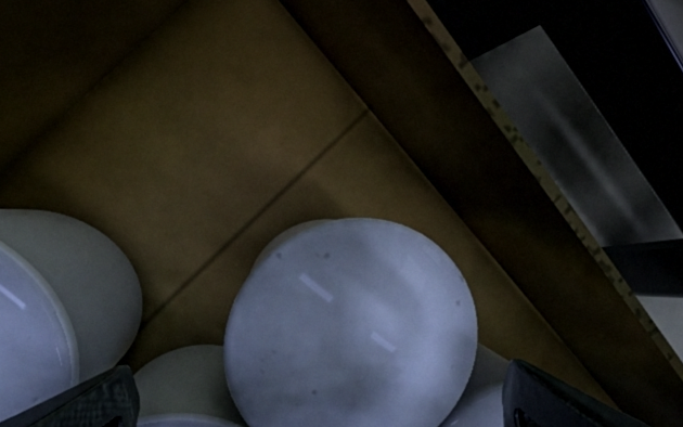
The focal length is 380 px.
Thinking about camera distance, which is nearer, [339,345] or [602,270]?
[339,345]

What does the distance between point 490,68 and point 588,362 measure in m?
0.195

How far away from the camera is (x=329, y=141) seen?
20.6cm

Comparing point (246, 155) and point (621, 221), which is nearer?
point (246, 155)

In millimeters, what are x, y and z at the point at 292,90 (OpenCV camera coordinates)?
(-25, -60, 203)

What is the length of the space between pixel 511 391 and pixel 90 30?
0.190m

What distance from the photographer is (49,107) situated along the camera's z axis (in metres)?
0.171

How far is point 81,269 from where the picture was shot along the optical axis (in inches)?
5.47

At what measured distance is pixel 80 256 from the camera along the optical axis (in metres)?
0.145

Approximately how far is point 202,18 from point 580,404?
0.211 m

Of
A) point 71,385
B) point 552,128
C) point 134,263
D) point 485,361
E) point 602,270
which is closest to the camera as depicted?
point 71,385

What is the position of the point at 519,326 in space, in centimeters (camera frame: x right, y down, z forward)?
(11.6, 7.5, 23.1)

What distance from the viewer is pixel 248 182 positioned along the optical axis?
0.199 m

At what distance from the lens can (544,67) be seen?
236 millimetres

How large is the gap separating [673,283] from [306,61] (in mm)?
245

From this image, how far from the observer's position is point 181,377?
0.493 ft

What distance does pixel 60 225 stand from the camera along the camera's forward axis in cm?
15.7

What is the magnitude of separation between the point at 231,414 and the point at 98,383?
0.064m

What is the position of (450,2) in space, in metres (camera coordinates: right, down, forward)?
(0.052, -0.096, 0.191)

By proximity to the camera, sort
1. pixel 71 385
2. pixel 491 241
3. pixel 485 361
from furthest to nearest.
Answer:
pixel 491 241 > pixel 485 361 > pixel 71 385

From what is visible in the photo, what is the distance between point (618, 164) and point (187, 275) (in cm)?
27.5

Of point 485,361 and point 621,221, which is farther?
point 621,221

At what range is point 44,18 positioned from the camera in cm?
13.6
